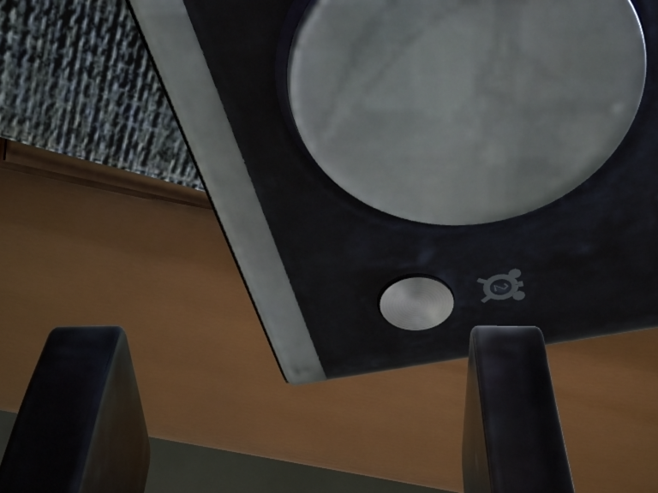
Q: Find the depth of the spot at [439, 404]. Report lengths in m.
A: 0.244 meters.
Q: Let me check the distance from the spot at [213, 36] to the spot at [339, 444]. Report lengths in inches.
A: 6.4 inches.
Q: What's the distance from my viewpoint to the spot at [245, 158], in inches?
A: 4.7 inches.
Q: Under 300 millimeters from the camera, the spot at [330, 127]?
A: Yes.
